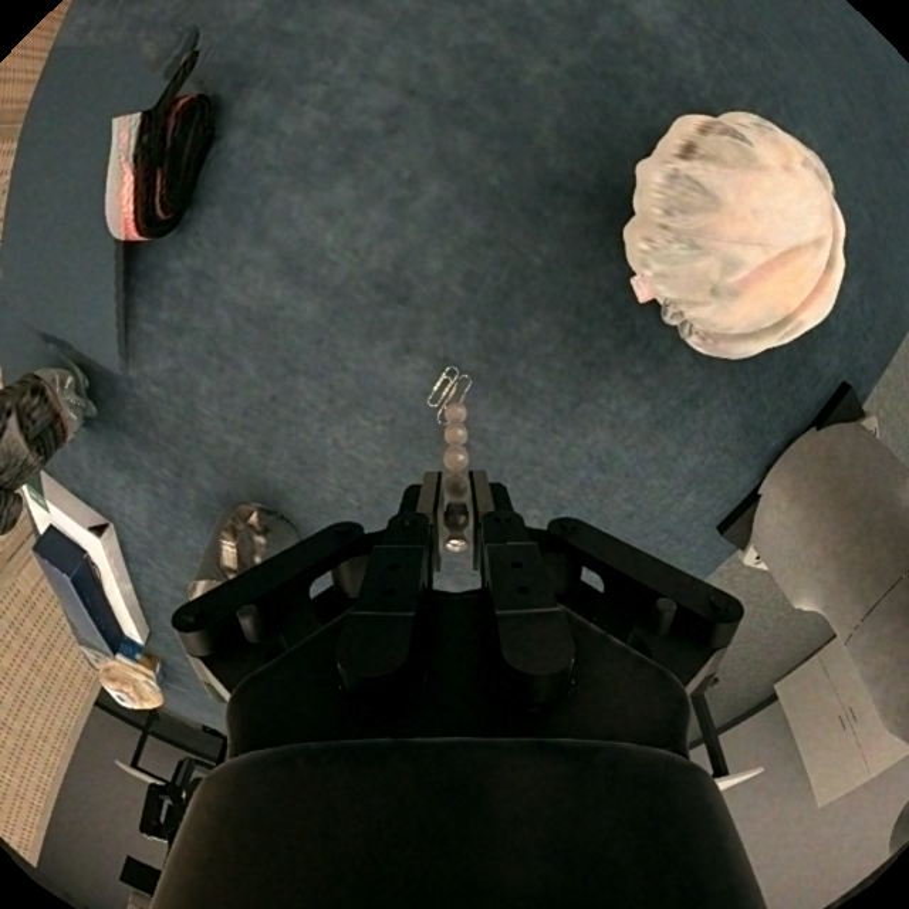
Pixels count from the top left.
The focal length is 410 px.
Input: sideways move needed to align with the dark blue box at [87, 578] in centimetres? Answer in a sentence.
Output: To line the gripper up with the dark blue box at [87, 578], it needs to move 39.8 cm to the left.
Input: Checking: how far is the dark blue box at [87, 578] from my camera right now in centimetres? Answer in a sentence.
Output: As far as I can tell, the dark blue box at [87, 578] is 30.7 cm from the camera.
